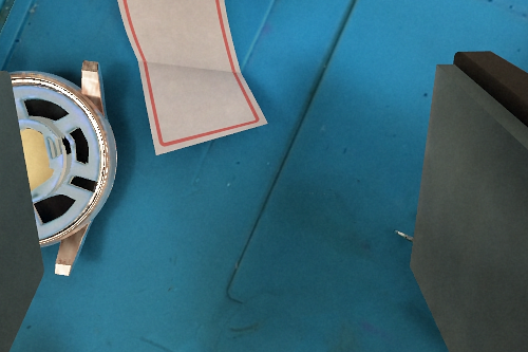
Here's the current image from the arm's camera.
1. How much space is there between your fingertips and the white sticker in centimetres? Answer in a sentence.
Distance from the claw tips to the white sticker is estimated at 8.5 centimetres.
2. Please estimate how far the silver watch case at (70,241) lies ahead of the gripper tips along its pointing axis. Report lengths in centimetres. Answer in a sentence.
Looking down the gripper's axis, the fingertips are behind the silver watch case by 5.7 centimetres.
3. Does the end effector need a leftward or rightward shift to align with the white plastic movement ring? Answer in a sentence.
The lateral correction needed for the white plastic movement ring is to the left.
